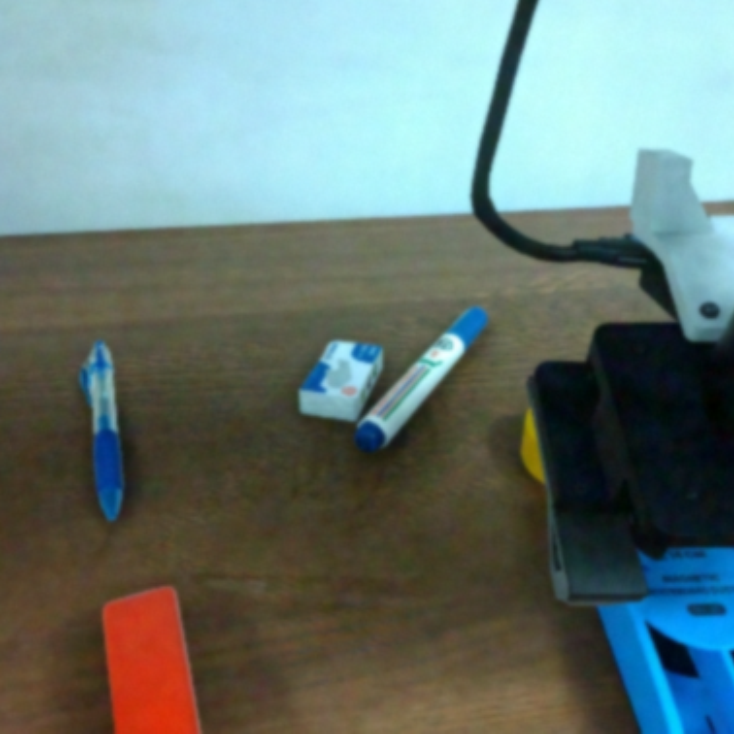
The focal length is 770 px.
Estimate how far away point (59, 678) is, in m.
0.260
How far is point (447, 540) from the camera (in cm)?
31.9
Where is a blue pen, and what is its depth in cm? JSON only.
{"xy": [103, 366], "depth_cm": 40.6}
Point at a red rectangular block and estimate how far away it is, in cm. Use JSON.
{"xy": [138, 653], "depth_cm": 23.0}
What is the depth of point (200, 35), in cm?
53.0
